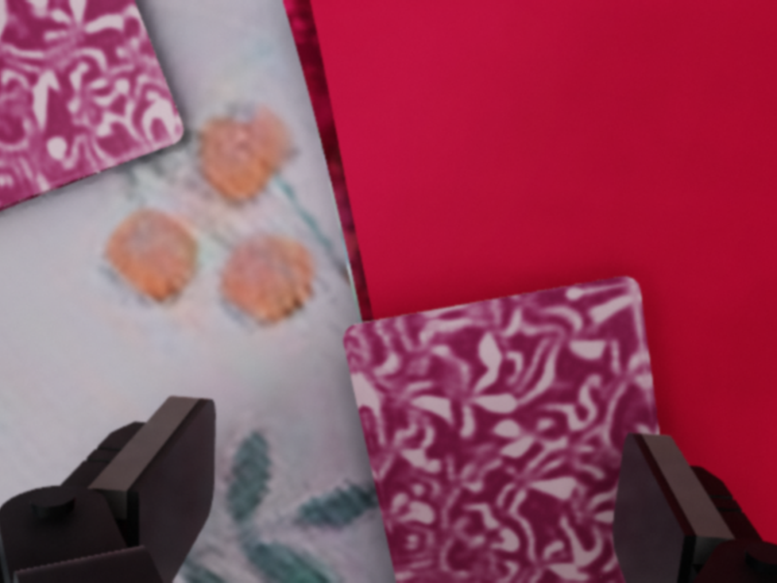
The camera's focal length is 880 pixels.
need to line the fingers up with the spot at pixel (16, 39), which way, left or right? left
Looking at the wrist camera feed, what's the up/down separation between the spot at pixel (30, 81) and the gripper's pointing line, in cm? Round it. 6 up
Teleop check: in the wrist view, should I jog up or down to line up with the spot at pixel (16, 39), and how far, in cm? Round it. 7 up
How far in front of the end effector tip, along its axis, is the spot at pixel (16, 39), in cm? Round it. Number only. 4
Would you say the spot at pixel (30, 81) is left or right of the gripper? left
